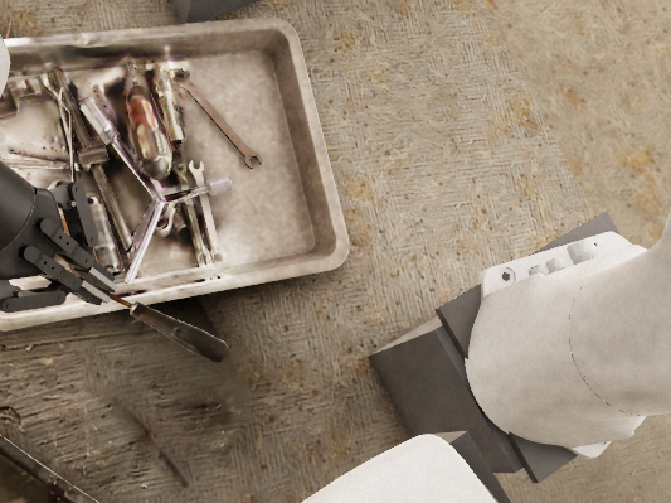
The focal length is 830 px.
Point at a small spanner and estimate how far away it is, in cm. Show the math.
Position in the image: (191, 88)
Opposite edges: (182, 79), (252, 157)
Apparent size = √((252 - 182)² + (157 - 79)²) = 105 px
Actual size ≈ 11.6 cm
Distance from the camera = focal length × actual size / apparent size = 830 × 11.6 / 105 = 91.7 cm
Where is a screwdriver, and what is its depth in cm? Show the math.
Position in the image: (149, 121)
Opposite edges: (129, 61), (161, 180)
Apparent size = √((161 - 129)² + (180 - 61)²) = 123 px
Actual size ≈ 13.6 cm
Distance from the camera = focal length × actual size / apparent size = 830 × 13.6 / 123 = 91.8 cm
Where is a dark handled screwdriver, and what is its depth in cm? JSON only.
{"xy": [178, 330], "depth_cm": 76.4}
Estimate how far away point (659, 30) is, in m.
1.119
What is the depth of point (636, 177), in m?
1.051
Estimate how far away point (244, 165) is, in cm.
91.5
